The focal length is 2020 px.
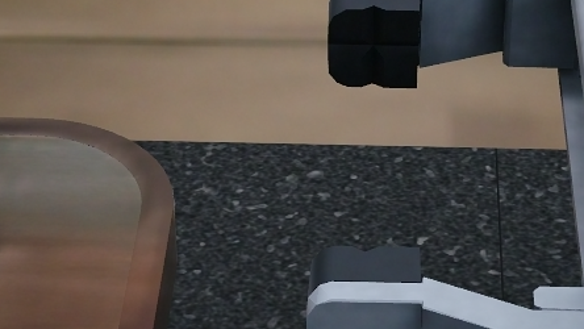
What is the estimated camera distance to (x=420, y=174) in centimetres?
188.2

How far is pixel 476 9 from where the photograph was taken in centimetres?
40.2

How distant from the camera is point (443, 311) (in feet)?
1.013

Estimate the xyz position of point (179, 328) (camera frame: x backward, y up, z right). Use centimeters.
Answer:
(-170.0, -13.7, -9.4)

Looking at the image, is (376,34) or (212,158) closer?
(376,34)

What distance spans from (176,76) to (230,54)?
68 mm

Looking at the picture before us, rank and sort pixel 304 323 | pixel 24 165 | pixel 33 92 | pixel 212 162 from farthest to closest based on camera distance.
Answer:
pixel 33 92
pixel 212 162
pixel 304 323
pixel 24 165

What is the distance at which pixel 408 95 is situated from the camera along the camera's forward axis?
6.618 ft

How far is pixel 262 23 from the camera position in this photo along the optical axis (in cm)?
213.8

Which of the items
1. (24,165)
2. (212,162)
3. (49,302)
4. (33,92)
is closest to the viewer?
(49,302)

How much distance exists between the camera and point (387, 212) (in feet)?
6.013

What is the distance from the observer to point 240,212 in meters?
1.836

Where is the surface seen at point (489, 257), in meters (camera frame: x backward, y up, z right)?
(-1.775, -0.082, 0.174)

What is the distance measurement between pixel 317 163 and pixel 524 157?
0.195m

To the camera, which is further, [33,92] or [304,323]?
[33,92]

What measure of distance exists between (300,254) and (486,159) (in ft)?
0.745

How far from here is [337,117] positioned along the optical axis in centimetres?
198.5

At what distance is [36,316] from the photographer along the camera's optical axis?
0.621 metres

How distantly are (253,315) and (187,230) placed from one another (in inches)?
5.34

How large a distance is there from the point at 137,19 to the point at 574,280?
24.69 inches

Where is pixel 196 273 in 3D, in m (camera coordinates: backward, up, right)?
(-1.762, -0.094, -0.083)

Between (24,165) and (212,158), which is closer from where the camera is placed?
(24,165)

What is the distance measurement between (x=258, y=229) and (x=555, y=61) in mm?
1415
